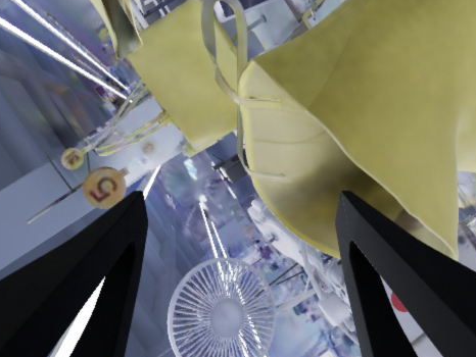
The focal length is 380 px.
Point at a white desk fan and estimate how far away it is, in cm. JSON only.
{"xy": [228, 320], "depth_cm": 65.5}
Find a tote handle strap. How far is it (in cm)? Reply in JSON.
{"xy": [239, 14], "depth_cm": 53.6}
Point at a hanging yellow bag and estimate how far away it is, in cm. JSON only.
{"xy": [169, 63], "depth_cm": 113.0}
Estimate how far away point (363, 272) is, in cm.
10.0
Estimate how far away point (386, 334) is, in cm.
9.1
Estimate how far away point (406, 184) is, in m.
0.228
